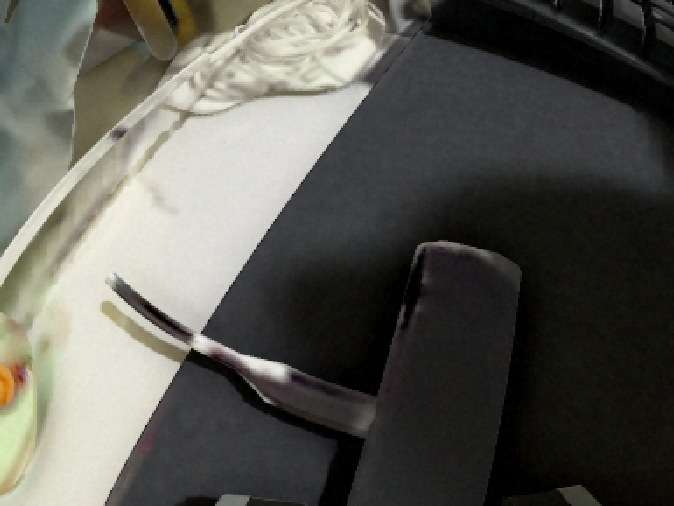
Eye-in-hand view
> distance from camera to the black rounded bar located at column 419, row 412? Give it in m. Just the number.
0.074
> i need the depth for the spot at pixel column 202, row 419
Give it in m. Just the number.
0.086
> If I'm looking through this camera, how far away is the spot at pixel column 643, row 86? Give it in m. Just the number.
0.124
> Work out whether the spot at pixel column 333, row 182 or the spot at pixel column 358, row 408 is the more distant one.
spot at pixel column 333, row 182
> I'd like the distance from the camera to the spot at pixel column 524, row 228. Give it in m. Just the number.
0.104
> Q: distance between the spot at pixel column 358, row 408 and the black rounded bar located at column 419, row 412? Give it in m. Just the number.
0.012
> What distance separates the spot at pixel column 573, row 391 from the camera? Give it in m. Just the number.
0.082
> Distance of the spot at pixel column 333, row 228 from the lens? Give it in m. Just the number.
0.108
